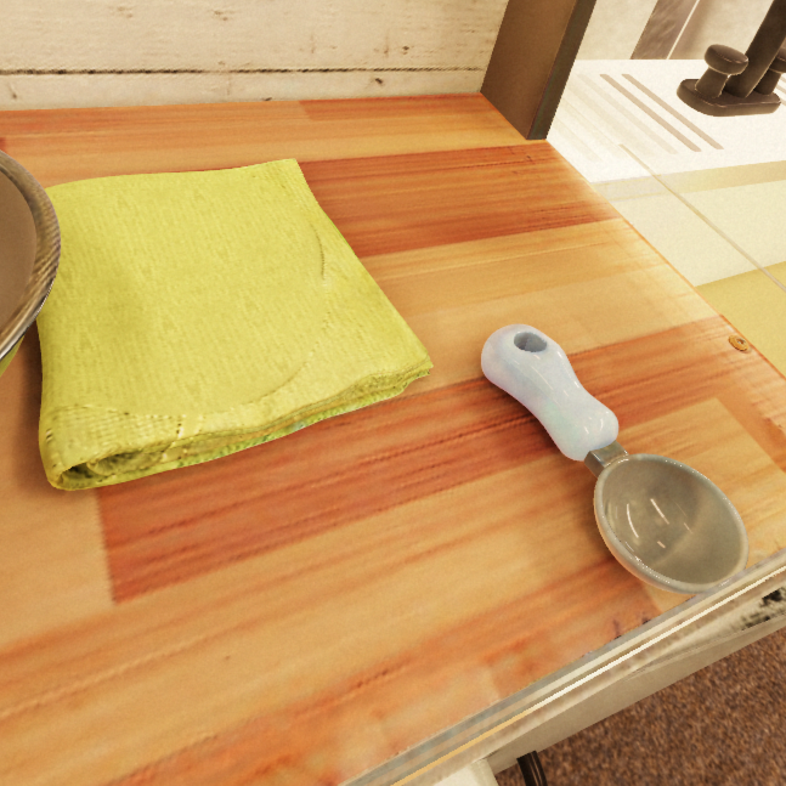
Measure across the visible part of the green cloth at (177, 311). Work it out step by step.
True size ≈ 9.2 cm
Opposite edges: (40, 346), (363, 265)
Size in the image = √((363 − 40)² + (346 − 265)²) = 333 px
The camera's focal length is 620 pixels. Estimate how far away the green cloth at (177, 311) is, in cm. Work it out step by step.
Distance from the camera = focal length × true size ÷ size in the image = 620 × 9.2 ÷ 333 = 17.1 cm
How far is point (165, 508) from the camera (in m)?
0.142
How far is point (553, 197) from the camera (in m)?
0.268
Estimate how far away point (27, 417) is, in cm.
15.0
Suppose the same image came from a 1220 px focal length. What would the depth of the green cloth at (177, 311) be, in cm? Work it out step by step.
Distance from the camera = focal length × true size ÷ size in the image = 1220 × 9.2 ÷ 333 = 33.7 cm
